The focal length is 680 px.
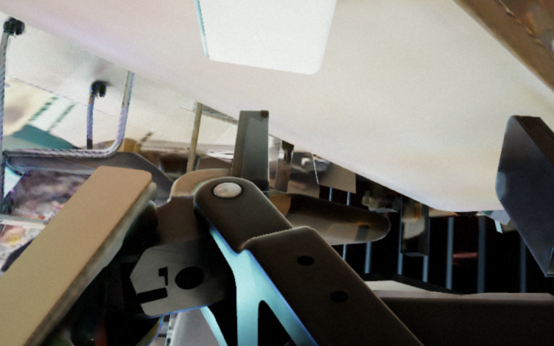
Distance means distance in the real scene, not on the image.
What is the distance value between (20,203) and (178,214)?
2008 mm

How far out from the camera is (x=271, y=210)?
0.116m

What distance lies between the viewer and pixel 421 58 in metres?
0.250

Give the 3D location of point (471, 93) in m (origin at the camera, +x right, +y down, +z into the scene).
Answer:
(0.079, -0.032, 0.276)

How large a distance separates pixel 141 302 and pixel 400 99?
0.196m

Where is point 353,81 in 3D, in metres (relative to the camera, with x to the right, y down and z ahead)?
(0.031, -0.037, 0.278)

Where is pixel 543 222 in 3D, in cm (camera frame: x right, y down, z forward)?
(5.6, 1.0, 14.2)

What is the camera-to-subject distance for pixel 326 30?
188mm

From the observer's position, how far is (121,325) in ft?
0.401

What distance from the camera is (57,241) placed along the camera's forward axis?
98mm

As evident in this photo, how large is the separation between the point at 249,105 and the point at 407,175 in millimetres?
129

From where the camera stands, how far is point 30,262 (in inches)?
3.68

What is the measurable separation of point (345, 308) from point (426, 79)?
19.4cm

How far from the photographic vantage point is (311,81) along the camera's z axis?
0.283 m

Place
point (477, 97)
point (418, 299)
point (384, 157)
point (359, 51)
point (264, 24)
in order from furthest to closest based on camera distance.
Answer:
point (384, 157) → point (477, 97) → point (359, 51) → point (264, 24) → point (418, 299)

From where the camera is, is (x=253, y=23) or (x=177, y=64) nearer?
(x=253, y=23)

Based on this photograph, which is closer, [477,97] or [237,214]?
[237,214]

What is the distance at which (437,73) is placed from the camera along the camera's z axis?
0.856 ft

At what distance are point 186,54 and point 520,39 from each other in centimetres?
12.7

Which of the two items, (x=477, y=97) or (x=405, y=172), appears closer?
(x=477, y=97)

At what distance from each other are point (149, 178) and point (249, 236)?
22mm

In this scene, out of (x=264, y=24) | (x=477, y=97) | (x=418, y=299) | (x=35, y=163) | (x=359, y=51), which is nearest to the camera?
(x=418, y=299)

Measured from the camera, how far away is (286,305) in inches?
3.56
